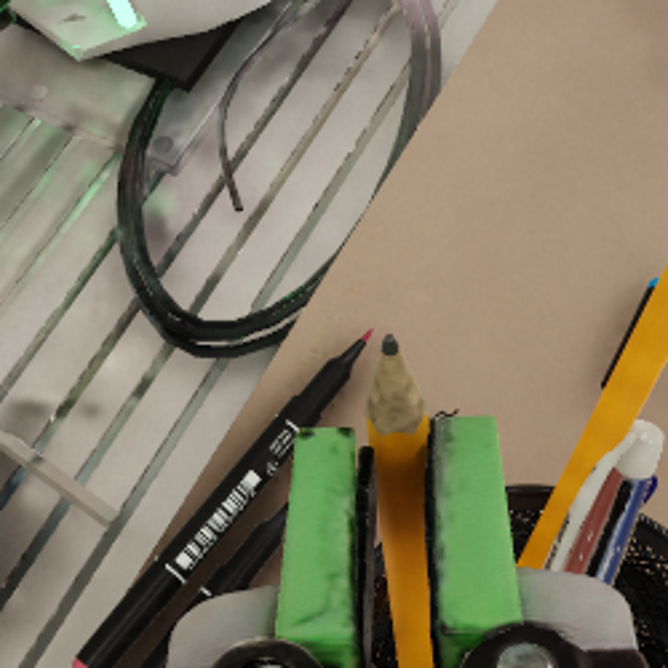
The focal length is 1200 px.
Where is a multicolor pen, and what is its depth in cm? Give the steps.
Pixel: (586, 522)
Endpoints: (579, 487), (638, 514)
Size in pixels = √((638 - 579)² + (514 - 487)²) = 65 px
Real size ≈ 1.2 cm
Distance from the camera = focal length × real size / size in pixels = 1200 × 1.2 / 65 = 22.2 cm
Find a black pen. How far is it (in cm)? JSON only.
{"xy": [105, 645], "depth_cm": 31.2}
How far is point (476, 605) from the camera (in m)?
0.118
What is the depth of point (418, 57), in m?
0.576
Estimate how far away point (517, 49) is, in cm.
41.4
